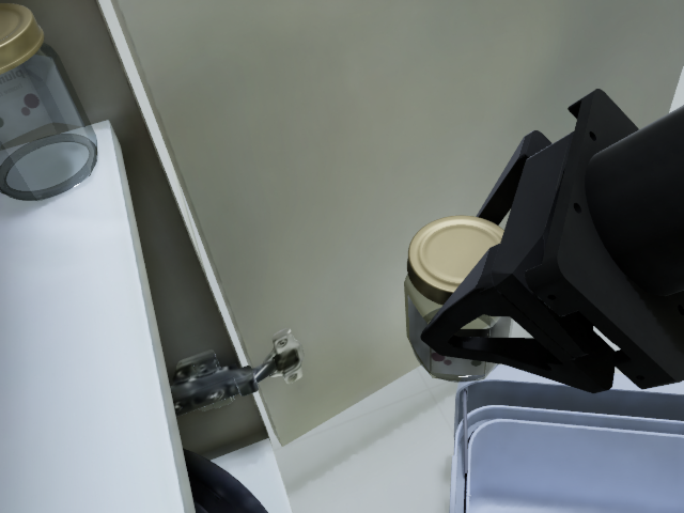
1. Depth to the point at (296, 41), please. Roughly is fine.
The depth is 34cm.
2. Nearer to camera: the point at (488, 134), or the point at (358, 68)?
The point at (358, 68) sits closer.
3. How far is the point at (358, 68) from the point at (296, 41)? Roughly is fine.
The distance is about 5cm.
4. How far is the point at (583, 282) located from the point at (388, 109)? Roughly is fine.
My estimate is 23cm.
5. What is the distance between the camera and the point at (583, 282)? Roughly is fine.
It's about 20cm away.
